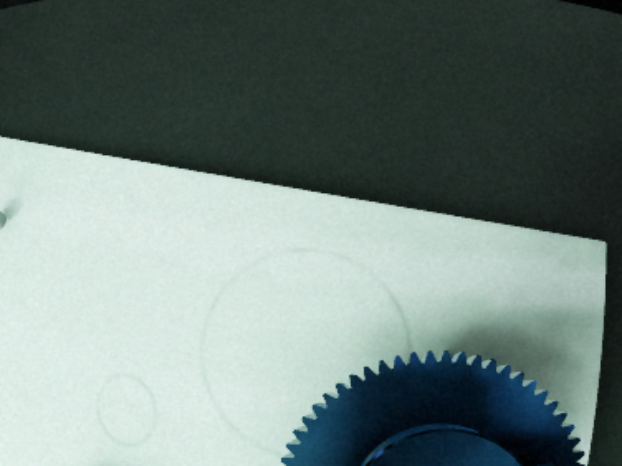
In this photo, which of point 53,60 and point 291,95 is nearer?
point 291,95

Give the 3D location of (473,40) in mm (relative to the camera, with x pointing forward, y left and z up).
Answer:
(163, -66, 80)

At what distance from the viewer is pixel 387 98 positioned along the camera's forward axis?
159 mm

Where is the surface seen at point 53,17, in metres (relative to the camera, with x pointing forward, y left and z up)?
(0.218, 0.161, 0.123)

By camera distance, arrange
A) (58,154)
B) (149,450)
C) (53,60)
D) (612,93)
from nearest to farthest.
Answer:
(149,450) → (612,93) → (58,154) → (53,60)

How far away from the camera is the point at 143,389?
0.13m

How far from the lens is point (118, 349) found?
0.14 metres

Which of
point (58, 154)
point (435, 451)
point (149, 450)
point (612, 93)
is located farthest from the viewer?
point (58, 154)

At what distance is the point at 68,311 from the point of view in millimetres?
143

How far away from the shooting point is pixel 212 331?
0.435ft

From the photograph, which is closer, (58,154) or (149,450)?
(149,450)

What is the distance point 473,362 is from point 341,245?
63 millimetres

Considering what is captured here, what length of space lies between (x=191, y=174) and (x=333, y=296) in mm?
66

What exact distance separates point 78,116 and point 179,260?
0.10 meters

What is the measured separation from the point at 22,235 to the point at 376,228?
0.14 meters

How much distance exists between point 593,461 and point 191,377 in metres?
0.13

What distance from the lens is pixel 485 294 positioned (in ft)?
0.40

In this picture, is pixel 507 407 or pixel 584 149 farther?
pixel 584 149

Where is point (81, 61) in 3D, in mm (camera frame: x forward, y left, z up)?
(196, 120, 83)

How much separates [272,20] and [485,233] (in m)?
0.13

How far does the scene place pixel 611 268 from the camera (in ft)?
0.41

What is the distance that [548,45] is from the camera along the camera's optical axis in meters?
0.16

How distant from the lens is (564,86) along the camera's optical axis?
14.9cm
